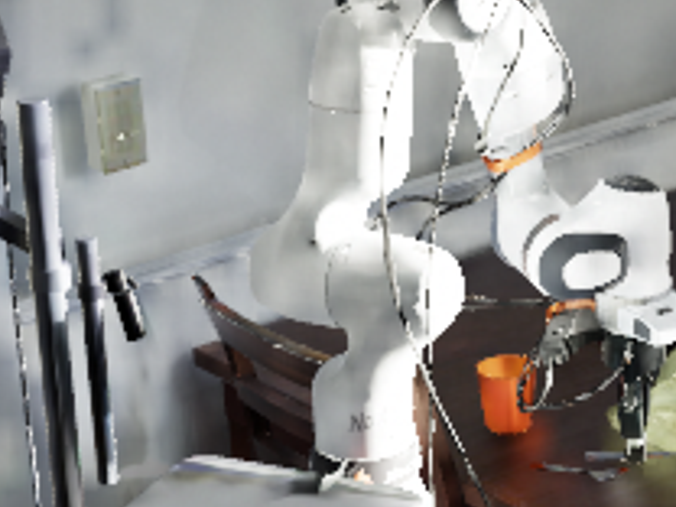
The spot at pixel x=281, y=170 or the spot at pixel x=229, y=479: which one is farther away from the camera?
the spot at pixel x=281, y=170
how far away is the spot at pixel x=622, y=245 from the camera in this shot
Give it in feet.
11.0 feet
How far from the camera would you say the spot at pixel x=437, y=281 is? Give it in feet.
10.2 feet
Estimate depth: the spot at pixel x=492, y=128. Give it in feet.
10.8 feet
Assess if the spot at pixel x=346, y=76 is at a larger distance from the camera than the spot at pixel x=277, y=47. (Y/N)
N
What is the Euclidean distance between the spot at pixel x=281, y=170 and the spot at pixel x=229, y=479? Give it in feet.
3.6 feet
